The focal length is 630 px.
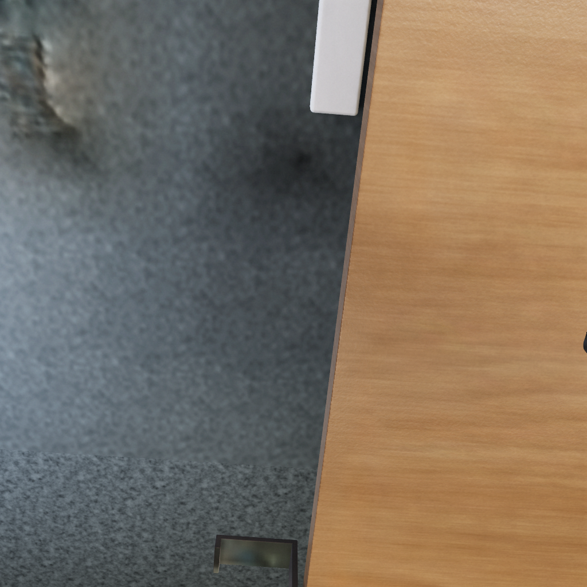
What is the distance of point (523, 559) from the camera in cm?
29.5

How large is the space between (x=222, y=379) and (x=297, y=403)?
12.8 centimetres

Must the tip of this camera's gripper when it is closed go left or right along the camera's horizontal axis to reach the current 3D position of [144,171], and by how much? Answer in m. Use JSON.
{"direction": "left", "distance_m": 0.198}

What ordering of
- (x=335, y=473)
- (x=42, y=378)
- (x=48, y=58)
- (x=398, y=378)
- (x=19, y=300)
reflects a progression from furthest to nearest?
(x=42, y=378) > (x=19, y=300) > (x=48, y=58) > (x=335, y=473) > (x=398, y=378)

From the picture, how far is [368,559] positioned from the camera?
29.5cm

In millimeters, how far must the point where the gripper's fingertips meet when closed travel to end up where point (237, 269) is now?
825

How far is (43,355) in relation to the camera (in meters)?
0.974

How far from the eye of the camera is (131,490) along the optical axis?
110.0 centimetres

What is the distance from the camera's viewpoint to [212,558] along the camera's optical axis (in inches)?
46.33

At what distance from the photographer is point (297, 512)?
3.689 ft

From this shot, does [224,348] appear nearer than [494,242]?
No

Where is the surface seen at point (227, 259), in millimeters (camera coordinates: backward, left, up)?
(-902, 95, 49)

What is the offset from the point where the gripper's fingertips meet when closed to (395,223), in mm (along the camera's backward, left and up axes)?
(-132, -37, 22)

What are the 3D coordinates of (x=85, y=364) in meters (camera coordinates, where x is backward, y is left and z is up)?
(-0.982, 0.325, -0.111)

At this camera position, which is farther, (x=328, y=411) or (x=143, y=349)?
(x=143, y=349)

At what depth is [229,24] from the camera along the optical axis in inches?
30.01

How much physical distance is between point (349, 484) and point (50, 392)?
0.844 metres

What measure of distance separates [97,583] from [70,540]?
0.121m

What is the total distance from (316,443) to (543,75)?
3.000 feet

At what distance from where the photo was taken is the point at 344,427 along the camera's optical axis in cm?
26.0

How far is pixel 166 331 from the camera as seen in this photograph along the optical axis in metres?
0.956

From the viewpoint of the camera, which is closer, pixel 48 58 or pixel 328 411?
pixel 328 411

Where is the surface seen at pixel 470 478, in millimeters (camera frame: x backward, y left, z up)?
(-273, -77, -80)

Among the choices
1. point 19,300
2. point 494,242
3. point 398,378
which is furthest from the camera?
point 19,300

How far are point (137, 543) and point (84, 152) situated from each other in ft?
2.377

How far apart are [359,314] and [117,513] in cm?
102.7

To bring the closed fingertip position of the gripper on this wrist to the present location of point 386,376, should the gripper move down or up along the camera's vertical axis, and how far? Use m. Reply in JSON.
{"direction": "down", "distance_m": 0.036}
